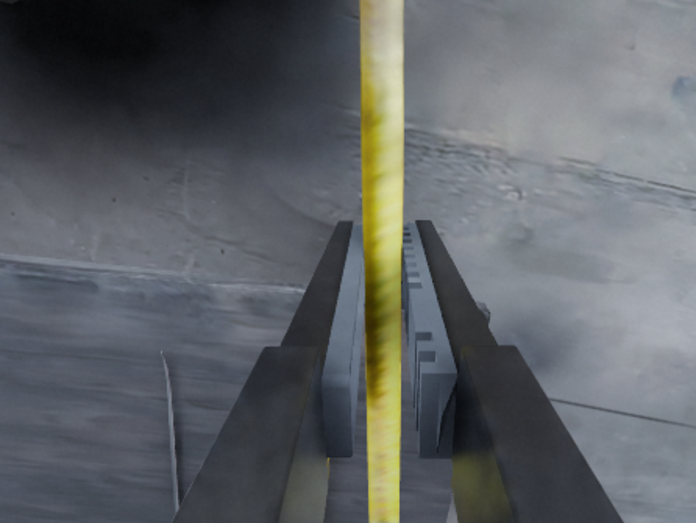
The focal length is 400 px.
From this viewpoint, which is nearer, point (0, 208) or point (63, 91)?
point (63, 91)

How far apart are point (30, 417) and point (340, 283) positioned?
0.976ft

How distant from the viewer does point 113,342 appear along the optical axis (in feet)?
0.80

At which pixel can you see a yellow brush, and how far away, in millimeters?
[383, 166], 71 millimeters

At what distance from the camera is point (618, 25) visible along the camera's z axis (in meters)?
0.23

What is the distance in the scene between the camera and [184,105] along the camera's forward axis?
0.28 m

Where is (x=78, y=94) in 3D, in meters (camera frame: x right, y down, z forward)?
(-0.181, -0.114, 0.280)

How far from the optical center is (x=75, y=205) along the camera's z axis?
0.31 meters

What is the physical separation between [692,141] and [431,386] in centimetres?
32.1

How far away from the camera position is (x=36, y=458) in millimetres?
285

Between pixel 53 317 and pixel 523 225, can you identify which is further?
pixel 523 225

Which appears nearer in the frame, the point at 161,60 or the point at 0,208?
the point at 161,60

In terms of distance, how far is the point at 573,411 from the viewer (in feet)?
1.13

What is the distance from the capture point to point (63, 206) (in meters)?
0.31

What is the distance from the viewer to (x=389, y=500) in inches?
4.75

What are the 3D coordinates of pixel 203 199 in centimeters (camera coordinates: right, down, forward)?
(-10.4, -4.7, 30.1)

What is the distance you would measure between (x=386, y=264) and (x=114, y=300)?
0.672 ft

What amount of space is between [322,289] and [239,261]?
0.27 metres
